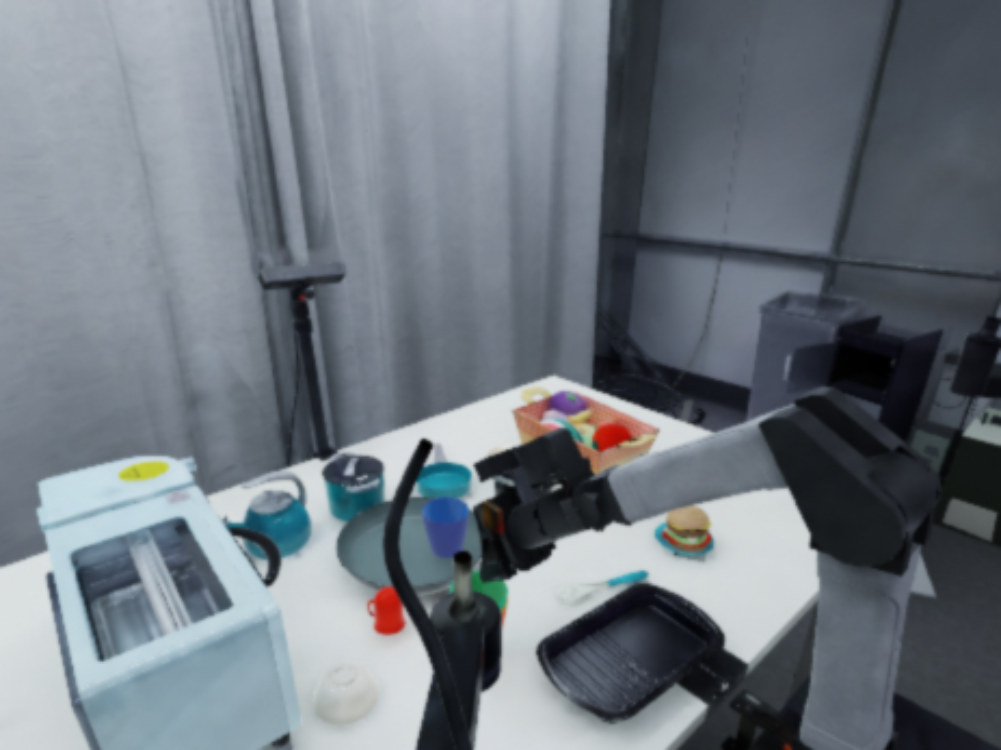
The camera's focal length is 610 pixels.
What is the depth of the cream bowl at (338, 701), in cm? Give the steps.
Physical size ≈ 7.8 cm
Opposite edges: (314, 692), (378, 692)
Size in pixels = 378 − 314 = 64 px
Depth = focal length × physical size ÷ size in pixels = 610 × 7.8 ÷ 64 = 74.3 cm
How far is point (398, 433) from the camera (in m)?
1.45
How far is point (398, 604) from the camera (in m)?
0.85
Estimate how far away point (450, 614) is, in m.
0.27
